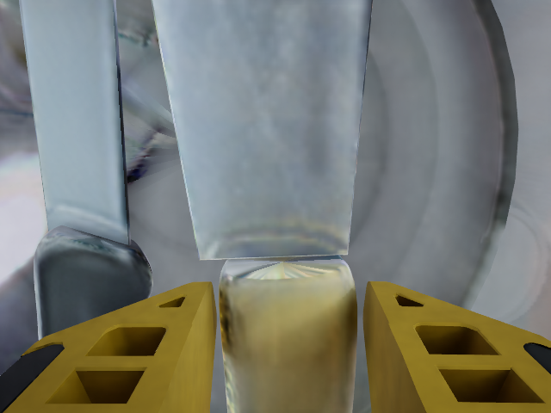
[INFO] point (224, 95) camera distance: 8.4 centimeters.
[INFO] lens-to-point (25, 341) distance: 15.5 centimeters.
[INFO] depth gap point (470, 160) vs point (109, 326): 4.2 centimeters.
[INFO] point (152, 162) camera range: 19.2 centimeters.
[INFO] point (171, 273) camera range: 20.0 centimeters.
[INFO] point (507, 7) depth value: 16.8 centimeters.
